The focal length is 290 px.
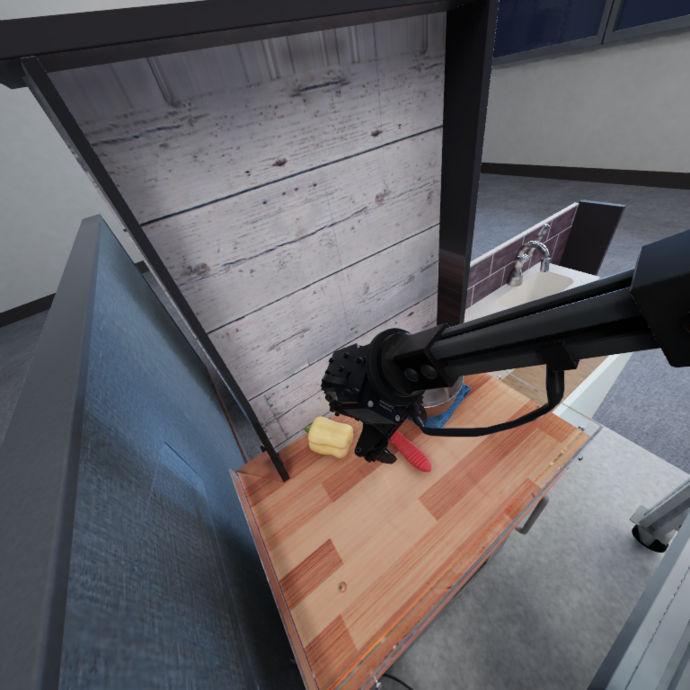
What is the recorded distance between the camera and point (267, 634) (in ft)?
1.30

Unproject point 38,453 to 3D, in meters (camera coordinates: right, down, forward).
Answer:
(-0.240, 0.085, 0.230)

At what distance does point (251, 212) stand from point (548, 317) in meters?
0.24

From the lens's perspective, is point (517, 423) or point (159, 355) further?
point (159, 355)

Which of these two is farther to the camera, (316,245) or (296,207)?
(316,245)

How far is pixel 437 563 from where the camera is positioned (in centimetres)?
30.7

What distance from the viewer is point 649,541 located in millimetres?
683

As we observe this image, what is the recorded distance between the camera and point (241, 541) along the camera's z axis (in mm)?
508

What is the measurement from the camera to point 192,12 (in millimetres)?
155

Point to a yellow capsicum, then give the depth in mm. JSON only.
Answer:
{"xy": [333, 433], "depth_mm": 399}

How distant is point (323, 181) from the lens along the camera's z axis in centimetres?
28.3

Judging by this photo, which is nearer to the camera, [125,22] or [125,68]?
[125,22]

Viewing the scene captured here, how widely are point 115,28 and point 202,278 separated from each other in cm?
15.5

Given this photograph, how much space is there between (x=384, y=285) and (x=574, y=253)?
24.51 inches

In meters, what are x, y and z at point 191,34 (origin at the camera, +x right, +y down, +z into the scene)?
(-0.083, -0.168, 0.160)

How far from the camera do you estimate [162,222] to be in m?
0.23

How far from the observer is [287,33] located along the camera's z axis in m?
0.21

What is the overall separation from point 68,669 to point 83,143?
26.9 centimetres
